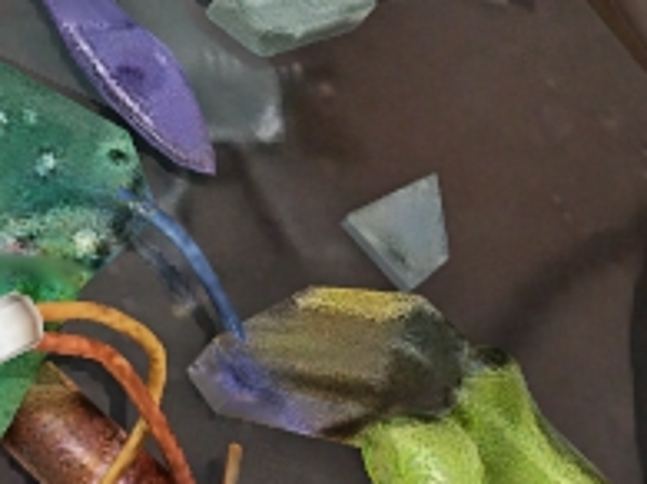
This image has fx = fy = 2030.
Check which of pixel (393, 455) and pixel (18, 333) is farther from the camera. Reply in plain English. Answer: Pixel (393, 455), it's more distant.
How far away from the viewer does the green handled pliers at (413, 416) sit? Reply in plain English. Answer: That's 38.9 centimeters.
how about pixel (170, 127), is it farther than 70 centimeters from the camera
True or false? Answer: False.
